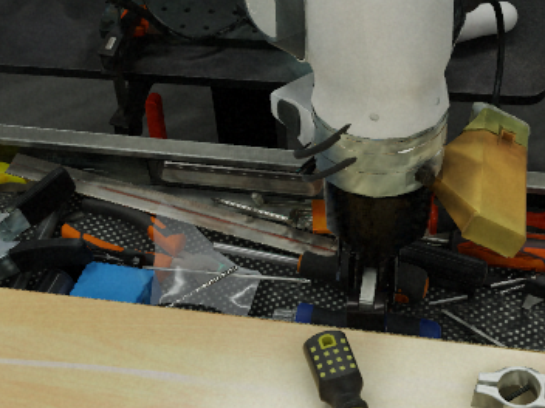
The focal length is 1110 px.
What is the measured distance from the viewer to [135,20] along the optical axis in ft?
3.733

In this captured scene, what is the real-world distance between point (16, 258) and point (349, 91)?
35.8 centimetres

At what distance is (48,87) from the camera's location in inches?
86.28

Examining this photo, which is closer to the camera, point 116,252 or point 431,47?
point 431,47

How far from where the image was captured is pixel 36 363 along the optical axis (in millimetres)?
741

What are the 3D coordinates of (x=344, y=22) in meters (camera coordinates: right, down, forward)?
(0.042, -0.106, 0.657)

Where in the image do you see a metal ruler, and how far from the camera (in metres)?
(205, 218), 0.960 metres

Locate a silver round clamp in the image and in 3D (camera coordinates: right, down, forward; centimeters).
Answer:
[486, 382], at (13.4, 11.2, 69.7)

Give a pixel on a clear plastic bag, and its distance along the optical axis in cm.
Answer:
(177,238), 92.4 cm

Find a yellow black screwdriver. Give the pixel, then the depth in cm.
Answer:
[329,350], 70.0 cm

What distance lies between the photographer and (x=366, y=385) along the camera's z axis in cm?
71.8

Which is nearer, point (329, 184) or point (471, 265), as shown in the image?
point (329, 184)

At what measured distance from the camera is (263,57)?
3.741 feet

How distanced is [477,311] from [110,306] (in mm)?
305

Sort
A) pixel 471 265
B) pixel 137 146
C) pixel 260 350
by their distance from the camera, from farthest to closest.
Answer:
1. pixel 137 146
2. pixel 471 265
3. pixel 260 350

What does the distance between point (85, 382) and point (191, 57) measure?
498mm

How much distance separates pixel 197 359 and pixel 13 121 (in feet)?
4.900

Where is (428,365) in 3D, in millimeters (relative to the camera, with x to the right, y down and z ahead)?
(101, 105, 725)

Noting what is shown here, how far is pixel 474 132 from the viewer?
0.783 m

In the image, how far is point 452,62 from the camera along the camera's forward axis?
1117mm

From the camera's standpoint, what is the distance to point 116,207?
0.968m
